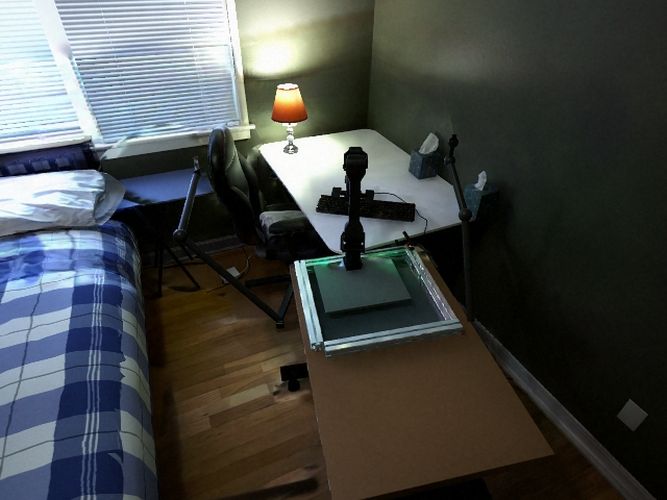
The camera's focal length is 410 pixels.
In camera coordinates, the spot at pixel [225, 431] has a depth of 6 ft.
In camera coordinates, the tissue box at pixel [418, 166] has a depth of 7 ft.
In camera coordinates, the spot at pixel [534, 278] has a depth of 6 ft.
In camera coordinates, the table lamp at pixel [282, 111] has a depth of 7 ft.
